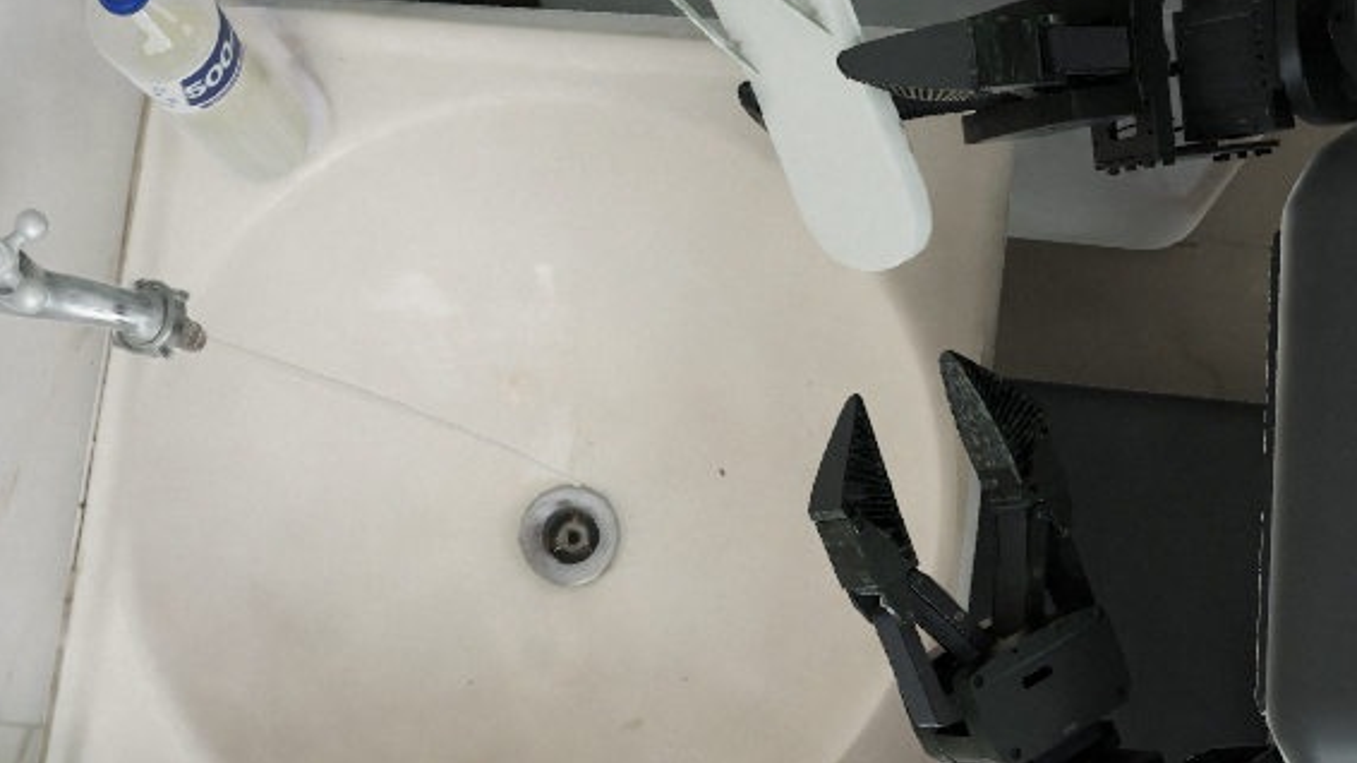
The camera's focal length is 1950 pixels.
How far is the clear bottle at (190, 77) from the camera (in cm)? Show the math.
Physical span ≈ 5.6 cm
Opposite edges: (160, 108), (239, 30)
Apparent span = √((239 - 160)² + (108 - 30)²) = 111 px
Depth = focal length × physical span / apparent span = 1950 × 5.6 / 111 = 98.4 cm
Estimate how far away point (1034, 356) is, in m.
1.934
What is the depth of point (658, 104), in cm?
108.1
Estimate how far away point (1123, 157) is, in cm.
88.2
